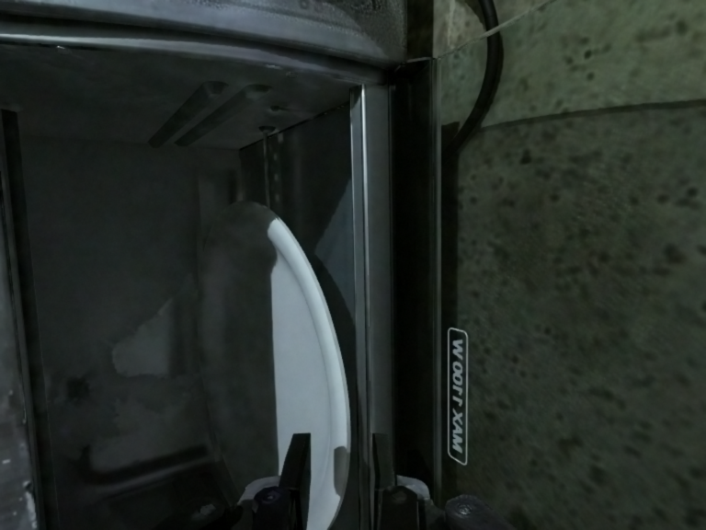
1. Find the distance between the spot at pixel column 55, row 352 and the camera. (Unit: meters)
Roughly 0.327 m
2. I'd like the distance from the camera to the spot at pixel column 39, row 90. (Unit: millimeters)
Roughly 193 mm
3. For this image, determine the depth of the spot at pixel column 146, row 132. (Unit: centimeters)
Roughly 28.7 cm
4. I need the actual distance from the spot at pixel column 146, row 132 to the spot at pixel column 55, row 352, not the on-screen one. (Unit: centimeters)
Roughly 18.2 cm
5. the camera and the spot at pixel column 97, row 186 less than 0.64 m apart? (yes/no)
Yes
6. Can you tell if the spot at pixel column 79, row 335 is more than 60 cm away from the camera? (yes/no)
No
